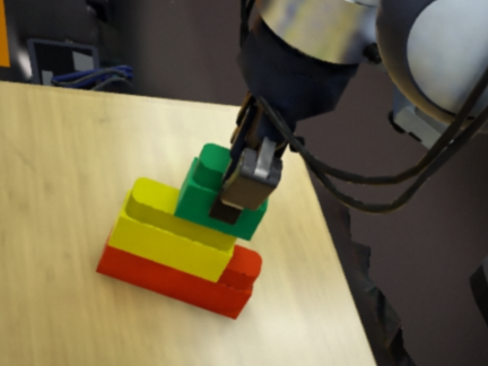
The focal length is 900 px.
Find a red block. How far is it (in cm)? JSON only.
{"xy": [137, 270], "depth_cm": 74.5}
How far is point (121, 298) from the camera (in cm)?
74.5
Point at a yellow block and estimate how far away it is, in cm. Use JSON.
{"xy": [206, 256], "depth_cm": 72.5}
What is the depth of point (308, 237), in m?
0.877
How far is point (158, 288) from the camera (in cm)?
75.8
